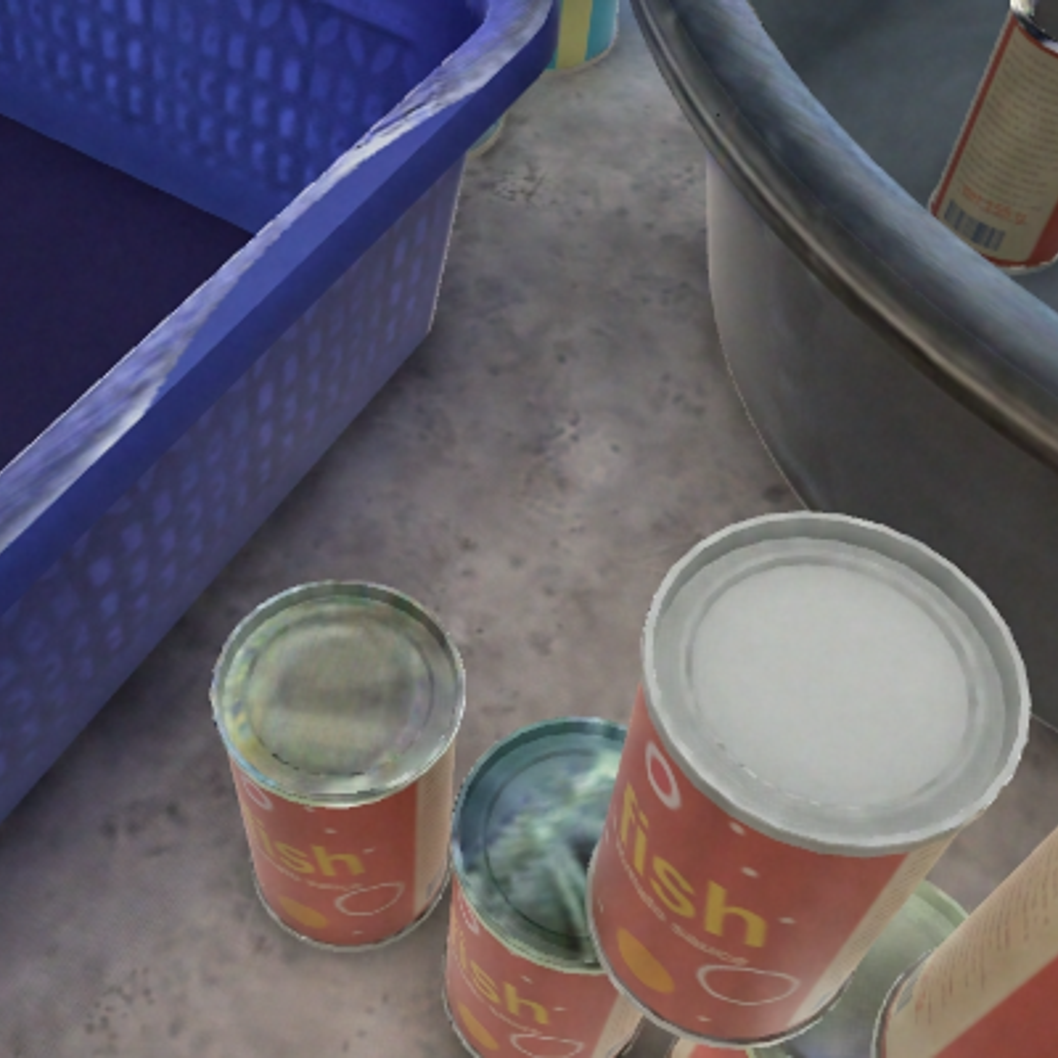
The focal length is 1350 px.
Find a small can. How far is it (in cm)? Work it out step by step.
Location: (361, 765)
Endpoints: (230, 765), (454, 765)
Apparent size = 454 - 230 = 224 px
Actual size ≈ 4.6 cm
Depth = focal length · actual size / apparent size = 1350 · 4.6 / 224 = 27.7 cm
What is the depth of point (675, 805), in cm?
18.1
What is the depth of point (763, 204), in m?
0.284
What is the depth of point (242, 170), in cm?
46.0
